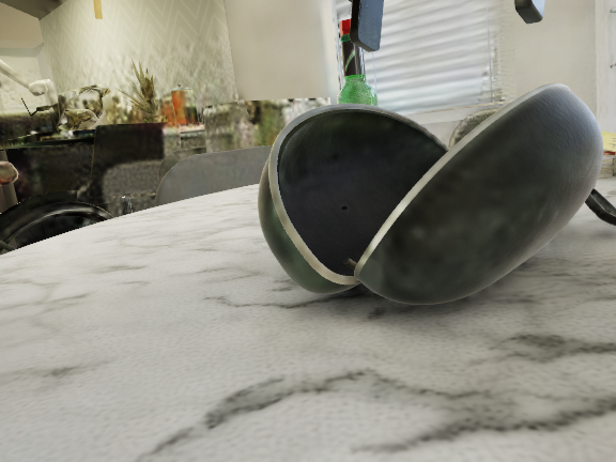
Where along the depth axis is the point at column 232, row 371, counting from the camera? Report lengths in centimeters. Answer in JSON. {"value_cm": 13.5}
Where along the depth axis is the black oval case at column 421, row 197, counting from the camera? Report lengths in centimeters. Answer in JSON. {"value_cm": 13.4}
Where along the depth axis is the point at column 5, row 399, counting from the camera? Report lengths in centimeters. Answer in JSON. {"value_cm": 13.7}
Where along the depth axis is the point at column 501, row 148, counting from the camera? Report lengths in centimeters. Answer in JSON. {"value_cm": 13.7}
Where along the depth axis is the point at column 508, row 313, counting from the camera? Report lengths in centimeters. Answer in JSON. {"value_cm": 14.9}
